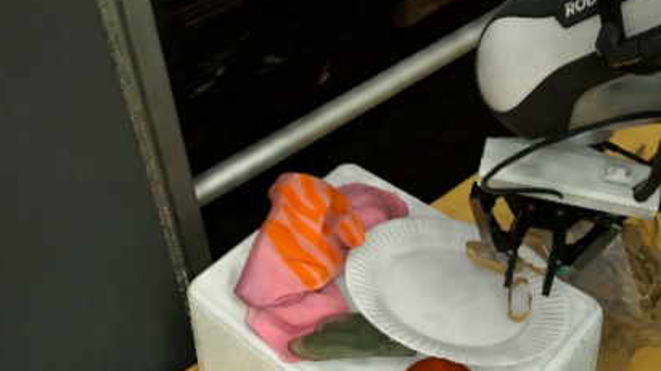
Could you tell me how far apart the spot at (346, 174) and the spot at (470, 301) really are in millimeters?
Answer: Approximately 246 mm
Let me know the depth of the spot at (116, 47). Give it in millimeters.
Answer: Approximately 771 mm
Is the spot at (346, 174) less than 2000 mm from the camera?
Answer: Yes
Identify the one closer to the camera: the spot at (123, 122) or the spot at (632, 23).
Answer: The spot at (632, 23)
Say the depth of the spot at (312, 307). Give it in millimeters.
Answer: Approximately 835 mm
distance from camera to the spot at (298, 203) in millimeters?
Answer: Approximately 840 mm
